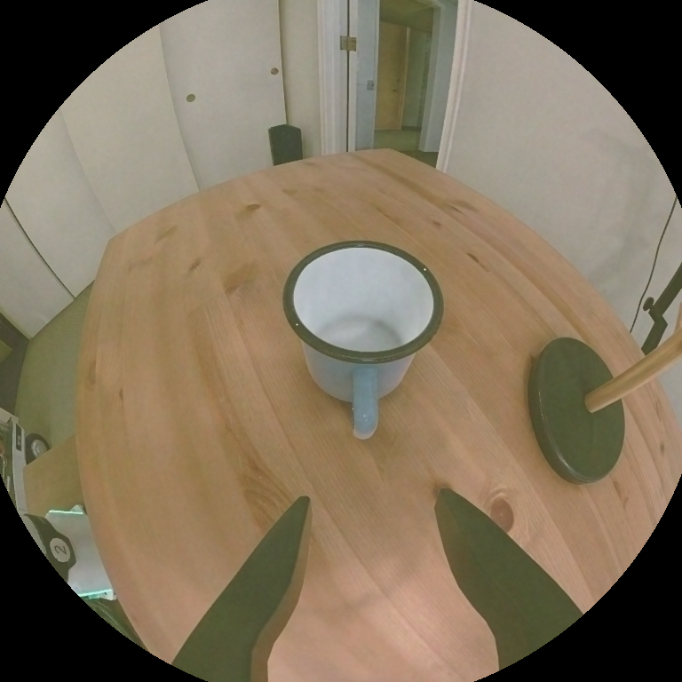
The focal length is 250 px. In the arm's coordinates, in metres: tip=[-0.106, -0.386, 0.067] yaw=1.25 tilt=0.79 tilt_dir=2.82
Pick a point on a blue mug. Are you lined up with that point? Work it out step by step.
Blue mug: pixel (386, 318)
Spot straight below the gripper: (357, 501)
Offset right in the picture ≈ 0.027 m
Offset up in the picture ≈ 0.142 m
Picture right, in the arm's axes = (cos(yaw), sin(yaw)) = (cos(1.25), sin(1.25)) = (0.315, 0.949)
Picture up, in the arm's axes = (-sin(yaw), cos(yaw)) = (-0.949, 0.315)
Move = offset right × picture right + offset up × picture up = 0.027 × (0.315, 0.949) + 0.142 × (-0.949, 0.315) = (-0.126, 0.070) m
New position = tip + move = (-0.106, -0.386) + (-0.126, 0.070) = (-0.232, -0.316) m
Length of the move = √((-0.126)² + 0.070²) = 0.144 m
Lined up (within 0.02 m)? 0.144 ≥ 0.02, so no
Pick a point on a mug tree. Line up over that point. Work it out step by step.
Mug tree: pixel (594, 430)
Spot straight below the gripper: (357, 501)
Offset right in the picture ≈ 0.225 m
Offset up in the picture ≈ 0.017 m
Picture right, in the arm's axes = (cos(yaw), sin(yaw)) = (cos(1.25), sin(1.25)) = (0.315, 0.949)
Picture up, in the arm's axes = (-sin(yaw), cos(yaw)) = (-0.949, 0.315)
Move = offset right × picture right + offset up × picture up = 0.225 × (0.315, 0.949) + 0.017 × (-0.949, 0.315) = (0.055, 0.219) m
New position = tip + move = (-0.106, -0.386) + (0.055, 0.219) = (-0.051, -0.167) m
Length of the move = √(0.055² + 0.219²) = 0.226 m
Lined up before the move (within 0.02 m)? 0.226 ≥ 0.02, so no
